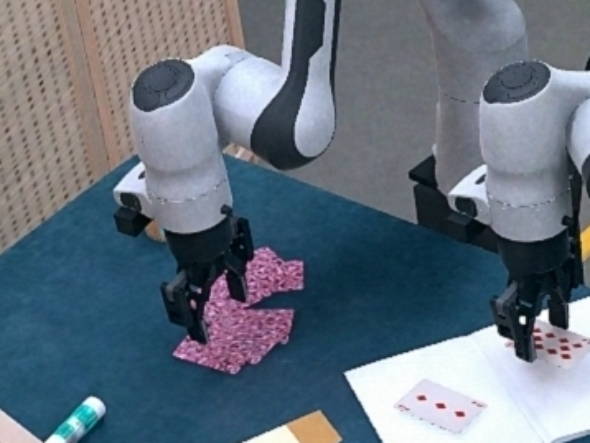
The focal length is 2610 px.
From where the picture was taken, the playing card at <234, 348> is about 3.0 m away.
From where the picture was taken, the spot at pixel <178, 198> is about 2.8 m away.
From where the picture was taken, the spot at pixel <473, 429> is about 2.8 m away.
